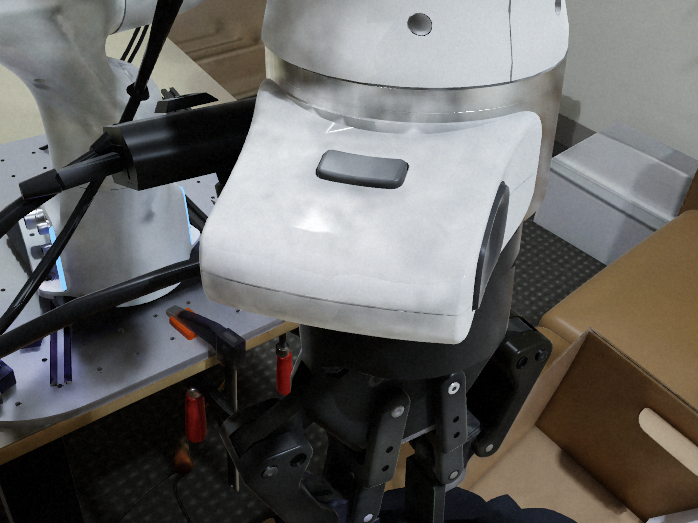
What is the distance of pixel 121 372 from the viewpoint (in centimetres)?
81.2

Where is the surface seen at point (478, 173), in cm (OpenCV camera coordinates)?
(3.1, -2.1, 17.9)

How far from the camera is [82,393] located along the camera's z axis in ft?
2.585

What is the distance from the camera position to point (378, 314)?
0.166 meters

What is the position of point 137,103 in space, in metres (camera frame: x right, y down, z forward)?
(-0.117, -0.088, 0.432)

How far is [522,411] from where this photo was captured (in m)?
0.932

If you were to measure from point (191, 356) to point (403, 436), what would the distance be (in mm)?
576

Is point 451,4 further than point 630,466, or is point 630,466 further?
point 630,466

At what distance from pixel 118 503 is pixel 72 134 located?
1041mm

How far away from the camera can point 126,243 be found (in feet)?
2.622

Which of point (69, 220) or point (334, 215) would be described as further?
point (69, 220)

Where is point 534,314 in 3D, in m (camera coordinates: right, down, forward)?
(0.498, 0.142, 2.034)

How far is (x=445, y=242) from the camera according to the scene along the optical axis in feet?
0.544

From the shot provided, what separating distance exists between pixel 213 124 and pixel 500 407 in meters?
0.162

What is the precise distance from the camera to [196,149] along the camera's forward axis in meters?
0.268

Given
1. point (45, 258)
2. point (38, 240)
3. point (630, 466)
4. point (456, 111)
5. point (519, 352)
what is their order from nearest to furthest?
point (456, 111) < point (519, 352) < point (45, 258) < point (38, 240) < point (630, 466)

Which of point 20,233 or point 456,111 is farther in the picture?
point 20,233

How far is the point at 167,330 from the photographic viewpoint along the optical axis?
860 millimetres

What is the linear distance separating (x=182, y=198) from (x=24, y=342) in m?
0.660

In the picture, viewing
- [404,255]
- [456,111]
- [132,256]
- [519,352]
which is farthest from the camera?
[132,256]

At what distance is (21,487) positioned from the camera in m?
0.840

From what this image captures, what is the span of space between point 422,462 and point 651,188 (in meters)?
1.992

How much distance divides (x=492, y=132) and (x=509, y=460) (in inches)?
37.52
